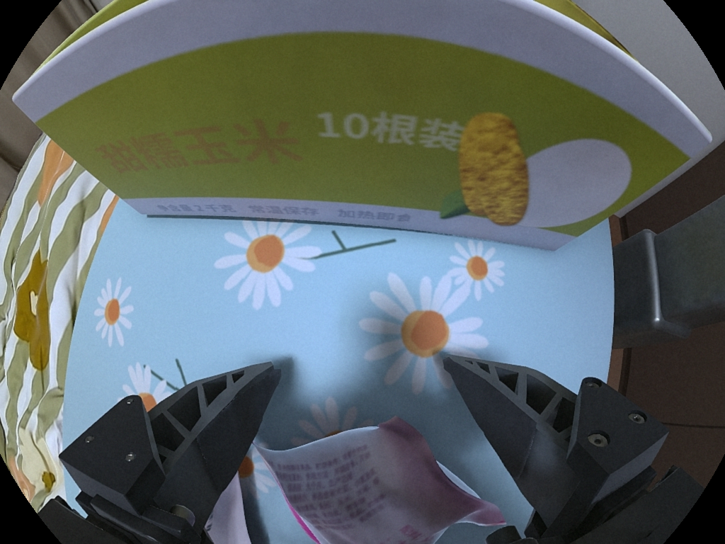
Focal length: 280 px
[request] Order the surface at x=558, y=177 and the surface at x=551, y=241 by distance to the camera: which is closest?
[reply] the surface at x=558, y=177
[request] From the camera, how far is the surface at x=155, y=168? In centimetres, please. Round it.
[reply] around 11 cm
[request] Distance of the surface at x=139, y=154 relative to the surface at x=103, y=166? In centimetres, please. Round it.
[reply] around 4 cm
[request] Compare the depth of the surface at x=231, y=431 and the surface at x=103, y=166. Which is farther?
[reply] the surface at x=103, y=166
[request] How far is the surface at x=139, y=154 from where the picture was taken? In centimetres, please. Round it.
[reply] around 9 cm
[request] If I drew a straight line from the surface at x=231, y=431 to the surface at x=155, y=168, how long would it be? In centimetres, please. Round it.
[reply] around 12 cm
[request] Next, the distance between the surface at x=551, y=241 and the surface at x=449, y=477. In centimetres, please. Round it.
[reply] around 15 cm
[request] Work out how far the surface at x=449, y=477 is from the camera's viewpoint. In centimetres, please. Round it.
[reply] around 9 cm
